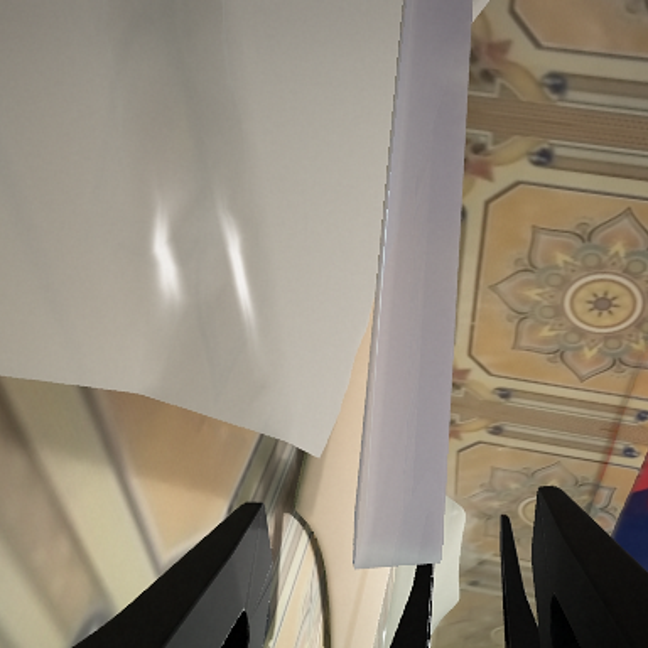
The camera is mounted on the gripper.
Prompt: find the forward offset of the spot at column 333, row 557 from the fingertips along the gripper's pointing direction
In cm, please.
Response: 21.5cm

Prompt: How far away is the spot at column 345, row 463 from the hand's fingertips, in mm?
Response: 299mm

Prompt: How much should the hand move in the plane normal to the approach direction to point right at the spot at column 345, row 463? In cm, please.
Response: left by 4.0cm; down by 18.0cm

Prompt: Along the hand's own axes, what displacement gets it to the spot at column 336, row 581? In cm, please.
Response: left by 4.8cm; down by 26.2cm; forward by 22.5cm

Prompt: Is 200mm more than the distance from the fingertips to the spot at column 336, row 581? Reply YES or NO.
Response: NO

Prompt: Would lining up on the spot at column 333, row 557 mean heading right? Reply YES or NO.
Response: NO

